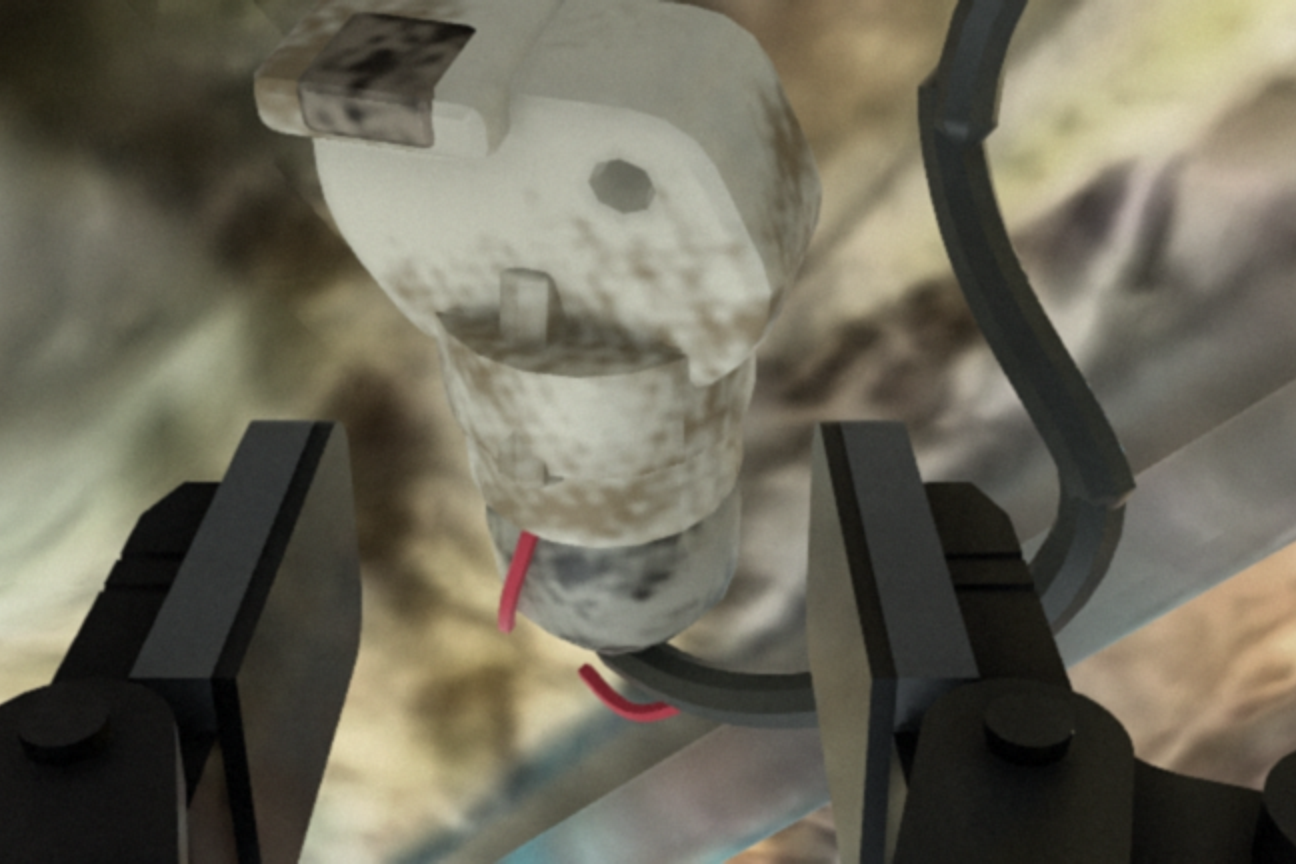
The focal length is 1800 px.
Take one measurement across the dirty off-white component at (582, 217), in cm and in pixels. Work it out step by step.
Actual span ≈ 4.2 cm
Edge pixels: (410, 319), (787, 98)
Span in the image = √((787 - 410)² + (319 - 98)²) = 437 px
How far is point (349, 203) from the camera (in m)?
0.17
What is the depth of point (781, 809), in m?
0.22
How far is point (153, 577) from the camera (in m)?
0.13
